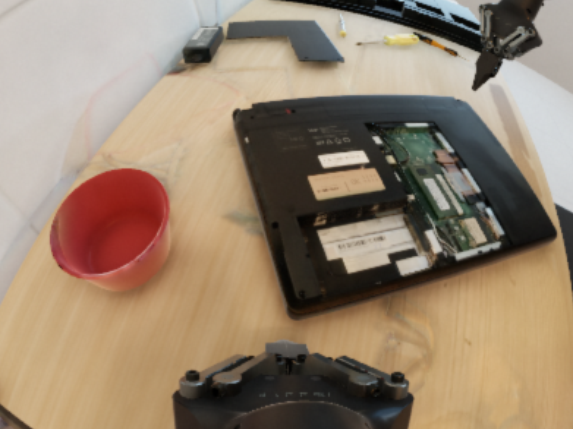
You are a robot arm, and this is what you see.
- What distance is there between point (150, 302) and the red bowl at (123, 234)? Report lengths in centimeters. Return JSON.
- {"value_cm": 7.3}
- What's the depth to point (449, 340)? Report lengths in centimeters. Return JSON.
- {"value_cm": 23.7}
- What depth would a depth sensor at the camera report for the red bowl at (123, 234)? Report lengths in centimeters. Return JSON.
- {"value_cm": 27.1}
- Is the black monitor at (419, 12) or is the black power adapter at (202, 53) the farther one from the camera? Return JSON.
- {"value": "black monitor"}
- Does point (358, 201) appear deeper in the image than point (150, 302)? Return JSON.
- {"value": true}
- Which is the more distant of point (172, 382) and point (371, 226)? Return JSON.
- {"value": "point (371, 226)"}
